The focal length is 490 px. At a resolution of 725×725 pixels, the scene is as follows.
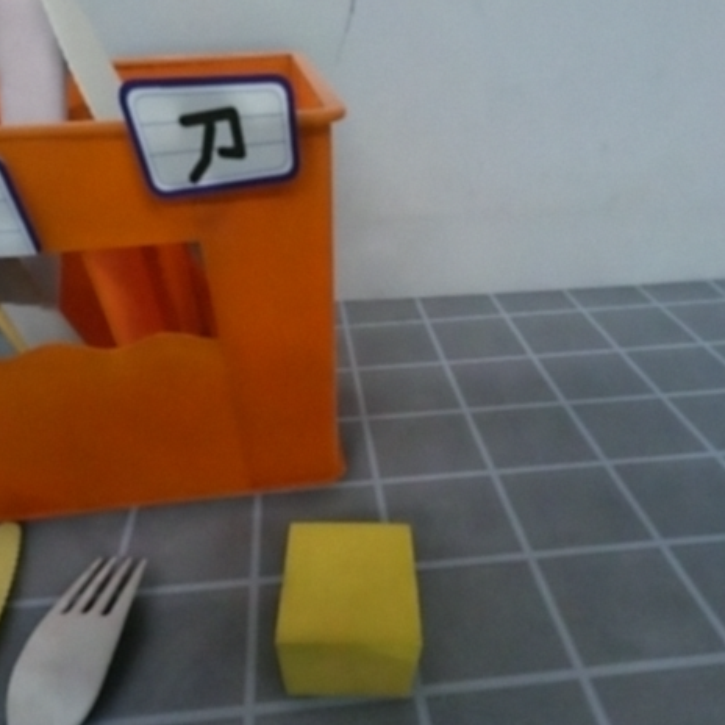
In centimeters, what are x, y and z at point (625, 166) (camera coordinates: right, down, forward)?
(14.3, -10.3, 28.9)

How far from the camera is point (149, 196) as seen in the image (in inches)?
4.53

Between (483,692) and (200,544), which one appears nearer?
(483,692)

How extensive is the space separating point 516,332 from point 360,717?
0.217 meters

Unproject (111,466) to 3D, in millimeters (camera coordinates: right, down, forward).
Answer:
(-88, 37, 162)

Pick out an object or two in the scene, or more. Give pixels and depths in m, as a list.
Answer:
- white fork (77, 647): 0.122 m
- white knife (69, 28): 0.143 m

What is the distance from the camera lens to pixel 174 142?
0.108 meters

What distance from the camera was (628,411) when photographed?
0.757 feet

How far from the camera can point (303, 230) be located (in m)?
0.128

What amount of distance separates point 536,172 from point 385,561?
0.238 metres

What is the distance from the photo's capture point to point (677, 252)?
0.323 meters

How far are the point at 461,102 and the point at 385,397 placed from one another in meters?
0.151

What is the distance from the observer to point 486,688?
13.0cm

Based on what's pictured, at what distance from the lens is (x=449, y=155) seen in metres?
0.274

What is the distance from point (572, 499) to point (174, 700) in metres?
0.153

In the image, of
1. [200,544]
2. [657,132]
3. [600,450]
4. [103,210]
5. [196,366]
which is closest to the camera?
[103,210]

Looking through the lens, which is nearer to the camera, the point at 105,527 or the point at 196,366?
the point at 196,366

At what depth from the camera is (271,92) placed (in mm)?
106
